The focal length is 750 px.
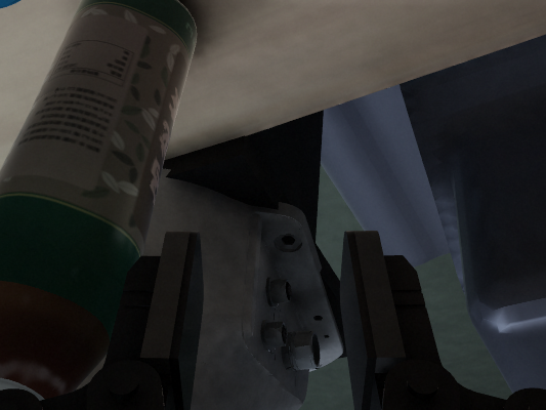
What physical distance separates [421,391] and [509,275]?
37.9 centimetres

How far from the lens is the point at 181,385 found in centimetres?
13.4

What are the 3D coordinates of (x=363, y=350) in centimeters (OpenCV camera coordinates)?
(1.6, 2.6, 13.4)

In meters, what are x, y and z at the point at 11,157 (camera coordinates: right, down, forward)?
(-0.091, -0.017, 0.263)

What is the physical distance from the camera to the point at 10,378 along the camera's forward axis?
0.714ft

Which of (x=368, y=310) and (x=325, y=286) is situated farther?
(x=325, y=286)

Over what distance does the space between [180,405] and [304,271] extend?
330mm

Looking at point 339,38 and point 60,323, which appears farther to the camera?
point 339,38

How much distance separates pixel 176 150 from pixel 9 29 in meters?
0.11

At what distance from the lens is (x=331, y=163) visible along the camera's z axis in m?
0.89

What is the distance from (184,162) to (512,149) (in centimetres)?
25.6

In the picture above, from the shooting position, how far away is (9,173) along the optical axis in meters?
0.25

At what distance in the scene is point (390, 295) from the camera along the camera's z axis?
0.14 meters

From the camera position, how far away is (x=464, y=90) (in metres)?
0.58

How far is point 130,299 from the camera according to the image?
0.478 feet

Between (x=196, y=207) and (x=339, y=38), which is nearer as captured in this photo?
(x=339, y=38)

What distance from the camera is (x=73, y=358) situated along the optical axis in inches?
9.06
